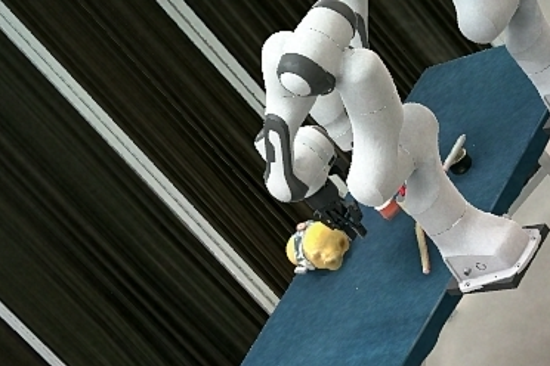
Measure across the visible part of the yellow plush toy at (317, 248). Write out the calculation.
Actual size ≈ 11.4 cm
Edge pixels: (314, 221), (320, 268)
Size in pixels = √((320 - 314)² + (268 - 221)²) = 47 px
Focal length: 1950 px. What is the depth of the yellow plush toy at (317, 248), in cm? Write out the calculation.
Depth = focal length · actual size / size in pixels = 1950 · 11.4 / 47 = 473.0 cm
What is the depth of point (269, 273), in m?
5.044
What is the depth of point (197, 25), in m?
5.208
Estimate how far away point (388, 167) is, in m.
4.029
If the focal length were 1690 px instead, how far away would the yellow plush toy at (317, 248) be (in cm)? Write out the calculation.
Depth = focal length · actual size / size in pixels = 1690 · 11.4 / 47 = 409.9 cm
